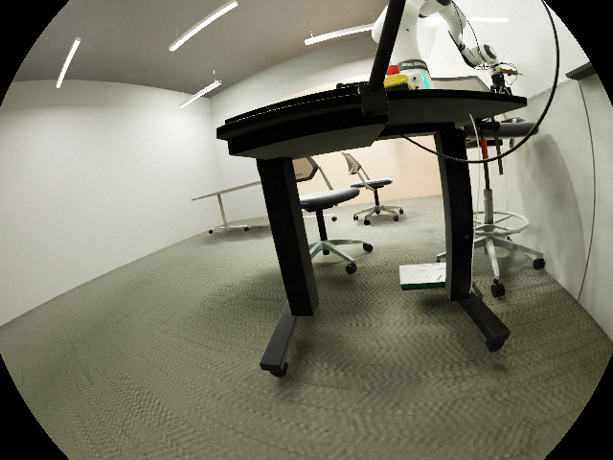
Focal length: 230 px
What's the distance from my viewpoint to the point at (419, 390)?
48.0 centimetres.

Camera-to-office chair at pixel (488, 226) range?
95.8 centimetres.

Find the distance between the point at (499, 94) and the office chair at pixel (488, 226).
90.4 centimetres.

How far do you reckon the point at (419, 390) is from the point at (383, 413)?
12.5 centimetres.

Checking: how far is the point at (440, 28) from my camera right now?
134.6 centimetres.

